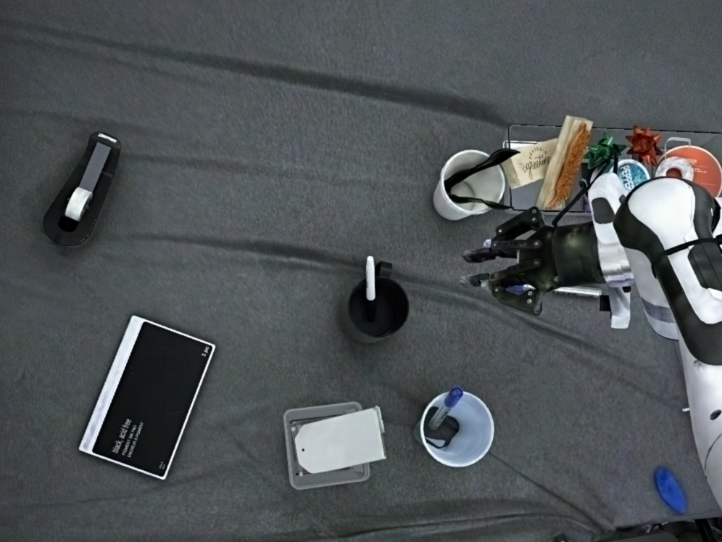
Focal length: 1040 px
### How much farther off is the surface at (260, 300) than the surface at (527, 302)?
About 0.24m.

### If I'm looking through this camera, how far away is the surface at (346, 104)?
Its depth is about 1.52m.

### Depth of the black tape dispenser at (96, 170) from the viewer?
It's roughly 1.39m from the lens.

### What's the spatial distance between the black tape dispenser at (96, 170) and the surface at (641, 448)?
Roughly 0.86m in a straight line.

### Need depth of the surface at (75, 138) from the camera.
The surface at (75, 138) sits about 1.45m away.

